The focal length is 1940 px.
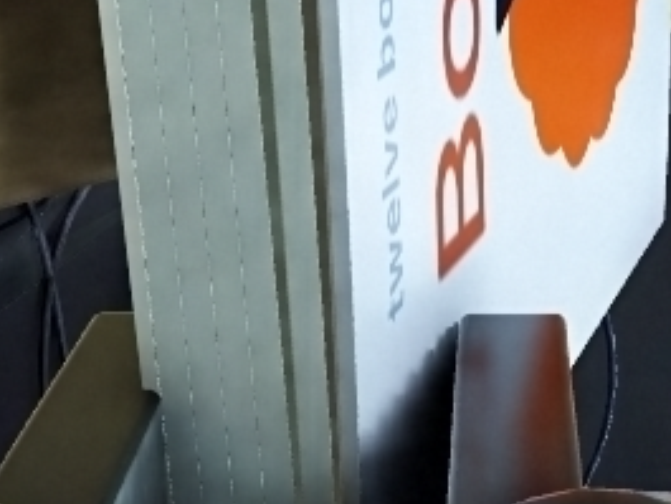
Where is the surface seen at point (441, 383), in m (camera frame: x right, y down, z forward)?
(0.007, 0.009, 0.132)

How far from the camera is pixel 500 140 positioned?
14.2 cm

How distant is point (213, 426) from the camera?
119 millimetres

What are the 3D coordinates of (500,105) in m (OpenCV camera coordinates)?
(0.012, -0.011, 0.141)

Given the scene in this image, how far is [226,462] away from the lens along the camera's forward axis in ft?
0.391

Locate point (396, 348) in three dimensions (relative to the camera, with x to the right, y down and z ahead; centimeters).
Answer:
(0.4, 0.6, 12.2)

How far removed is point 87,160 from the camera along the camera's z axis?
0.529ft

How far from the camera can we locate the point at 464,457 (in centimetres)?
10.8

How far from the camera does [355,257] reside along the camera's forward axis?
113 mm

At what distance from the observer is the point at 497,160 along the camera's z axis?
141mm

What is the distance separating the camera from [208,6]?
0.361 ft

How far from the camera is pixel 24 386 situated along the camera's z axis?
3.838ft

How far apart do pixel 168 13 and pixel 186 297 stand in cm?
1.7
